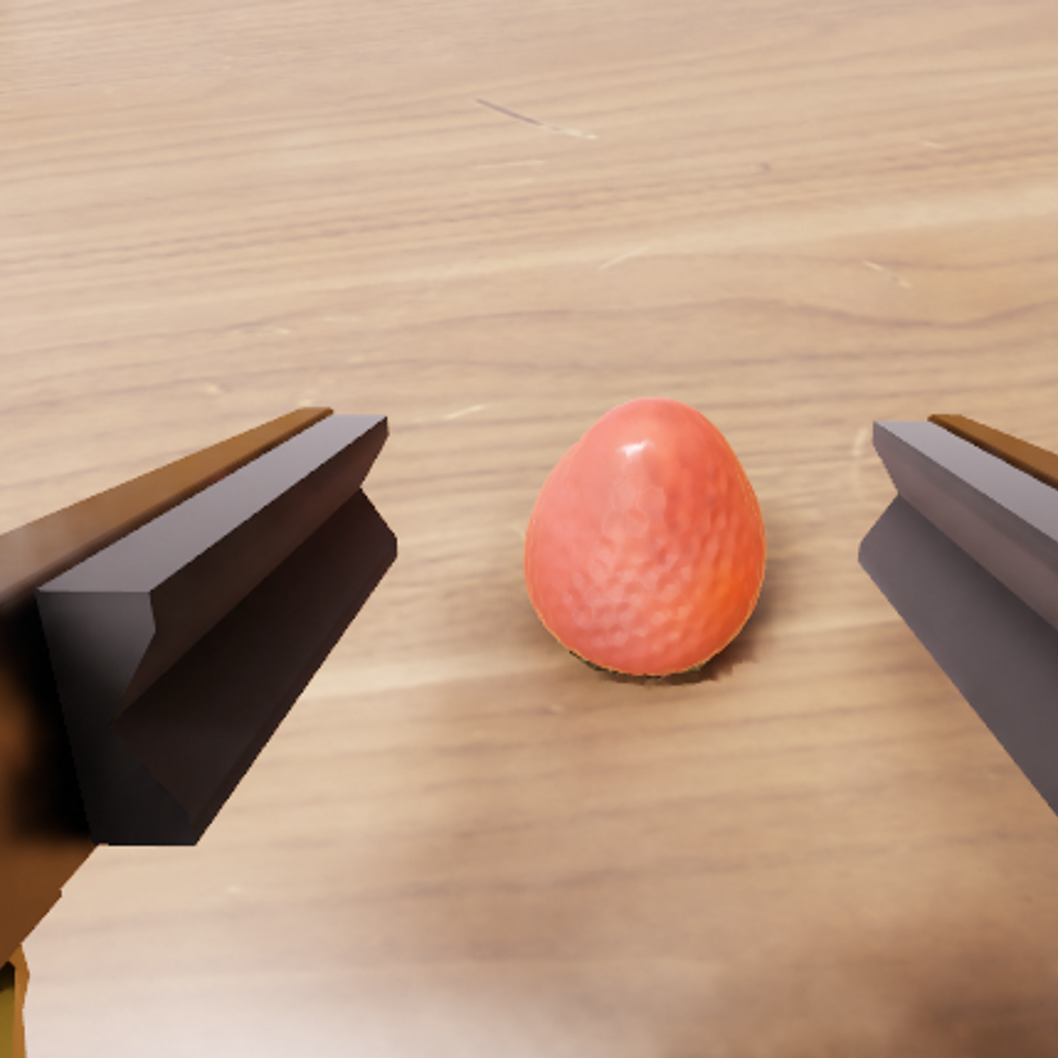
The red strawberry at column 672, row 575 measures 4.3 cm across.
